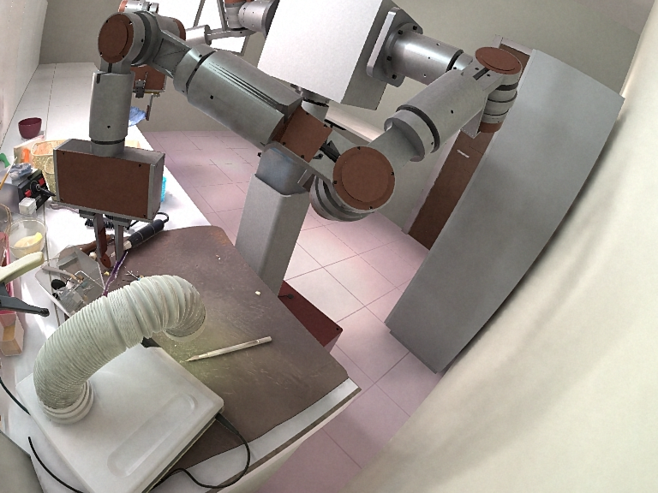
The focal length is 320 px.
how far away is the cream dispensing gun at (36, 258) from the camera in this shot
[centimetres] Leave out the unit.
33.4

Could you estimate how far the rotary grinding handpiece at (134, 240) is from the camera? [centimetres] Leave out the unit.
55.1

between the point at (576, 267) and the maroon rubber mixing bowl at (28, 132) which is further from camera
maroon rubber mixing bowl at (28, 132)

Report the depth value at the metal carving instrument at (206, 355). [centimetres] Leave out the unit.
44.2

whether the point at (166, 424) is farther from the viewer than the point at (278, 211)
No.

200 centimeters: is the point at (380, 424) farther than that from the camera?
No.

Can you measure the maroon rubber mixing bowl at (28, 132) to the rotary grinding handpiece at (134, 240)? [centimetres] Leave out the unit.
79.9

